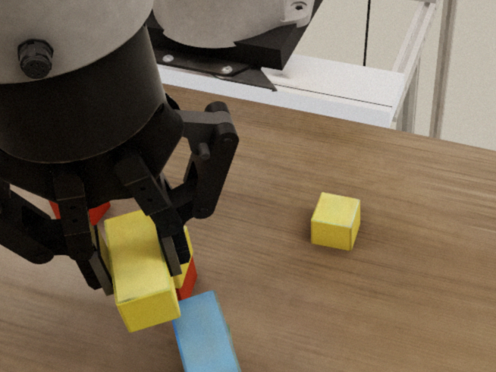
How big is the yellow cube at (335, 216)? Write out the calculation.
Physical size ≈ 3.9 cm
Edge pixels: (330, 247), (340, 195)
Apparent size = √((340 − 330)² + (247 − 195)²) = 53 px
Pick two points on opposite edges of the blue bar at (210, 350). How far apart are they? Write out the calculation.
Physical size ≈ 2.9 cm
Edge pixels: (182, 360), (232, 344)
Apparent size = √((232 − 182)² + (360 − 344)²) = 52 px
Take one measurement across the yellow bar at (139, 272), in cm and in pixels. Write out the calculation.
Physical size ≈ 6.6 cm
Edge pixels: (123, 214), (154, 325)
Apparent size = √((154 − 123)² + (325 − 214)²) = 115 px
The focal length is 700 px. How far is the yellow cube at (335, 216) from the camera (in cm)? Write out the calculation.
Depth = focal length × physical size ÷ apparent size = 700 × 3.9 ÷ 53 = 51.5 cm
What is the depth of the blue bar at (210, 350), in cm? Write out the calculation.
Depth = focal length × physical size ÷ apparent size = 700 × 2.9 ÷ 52 = 39.0 cm
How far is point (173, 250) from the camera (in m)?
0.38
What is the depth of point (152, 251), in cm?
38.4
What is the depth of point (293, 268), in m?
0.51
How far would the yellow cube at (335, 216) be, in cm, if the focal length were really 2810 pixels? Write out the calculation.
Depth = focal length × physical size ÷ apparent size = 2810 × 3.9 ÷ 53 = 206.8 cm
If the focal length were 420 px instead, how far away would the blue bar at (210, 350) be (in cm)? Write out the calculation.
Depth = focal length × physical size ÷ apparent size = 420 × 2.9 ÷ 52 = 23.4 cm
